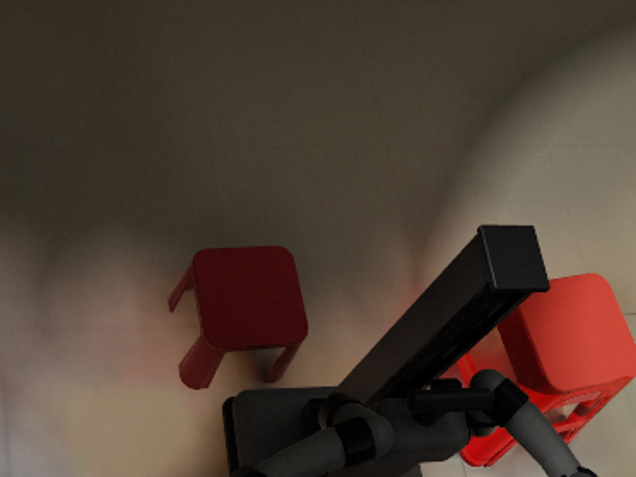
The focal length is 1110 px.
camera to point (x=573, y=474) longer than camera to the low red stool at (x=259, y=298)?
Nope
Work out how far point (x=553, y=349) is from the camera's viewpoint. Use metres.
2.84 meters
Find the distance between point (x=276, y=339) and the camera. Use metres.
2.83 meters
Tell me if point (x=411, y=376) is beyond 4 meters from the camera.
Nope
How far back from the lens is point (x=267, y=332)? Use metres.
2.83 meters
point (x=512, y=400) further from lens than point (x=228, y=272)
Nope
